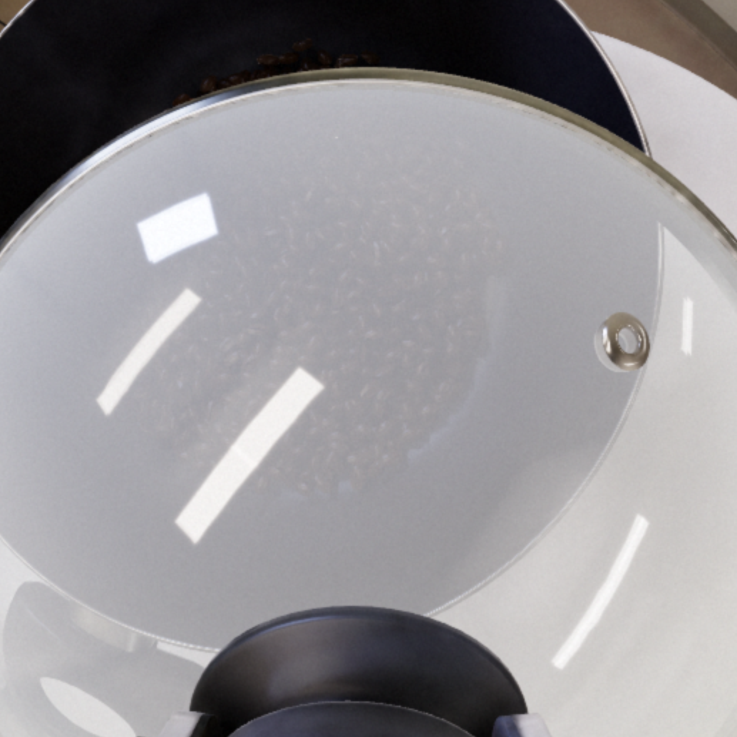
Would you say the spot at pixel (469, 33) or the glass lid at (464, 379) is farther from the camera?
the spot at pixel (469, 33)

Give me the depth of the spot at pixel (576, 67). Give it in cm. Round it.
13 cm

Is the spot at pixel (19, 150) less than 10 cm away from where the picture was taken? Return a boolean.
false

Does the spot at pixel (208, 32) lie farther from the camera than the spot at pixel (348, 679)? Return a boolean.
true

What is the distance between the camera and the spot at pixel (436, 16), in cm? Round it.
17 cm

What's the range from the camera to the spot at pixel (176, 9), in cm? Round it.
17 cm

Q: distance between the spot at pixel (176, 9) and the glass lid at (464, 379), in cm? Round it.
20 cm

